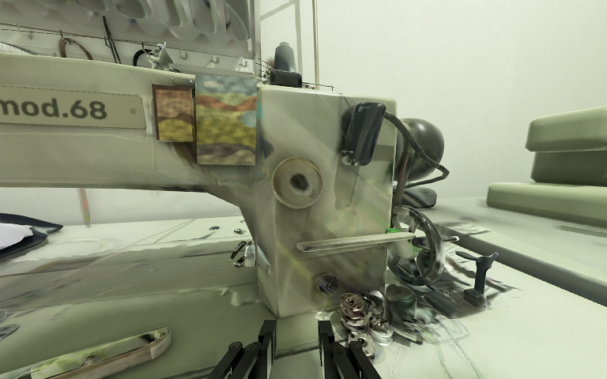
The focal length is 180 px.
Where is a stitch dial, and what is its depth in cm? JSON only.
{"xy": [304, 175], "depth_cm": 14.1}
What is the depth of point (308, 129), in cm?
15.9
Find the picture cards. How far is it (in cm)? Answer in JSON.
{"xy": [217, 147], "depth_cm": 14.3}
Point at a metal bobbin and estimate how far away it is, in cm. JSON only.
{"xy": [347, 300], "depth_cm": 15.9}
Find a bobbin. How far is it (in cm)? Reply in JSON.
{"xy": [380, 321], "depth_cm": 15.8}
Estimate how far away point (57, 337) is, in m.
0.150
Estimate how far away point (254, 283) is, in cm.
21.9
